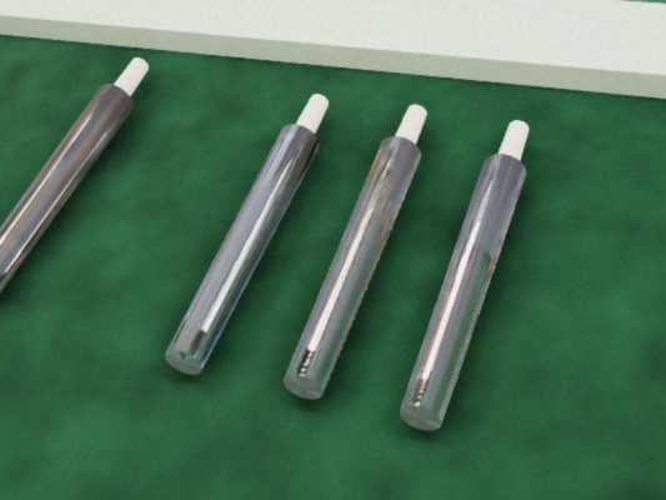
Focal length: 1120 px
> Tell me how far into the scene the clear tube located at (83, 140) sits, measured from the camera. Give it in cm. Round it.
around 45 centimeters
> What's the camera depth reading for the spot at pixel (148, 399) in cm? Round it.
around 37 centimeters
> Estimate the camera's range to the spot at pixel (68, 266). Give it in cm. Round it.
around 42 centimeters
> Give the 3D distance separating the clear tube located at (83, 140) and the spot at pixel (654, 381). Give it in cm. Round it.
around 24 centimeters
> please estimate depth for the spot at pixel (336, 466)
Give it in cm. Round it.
around 34 centimeters
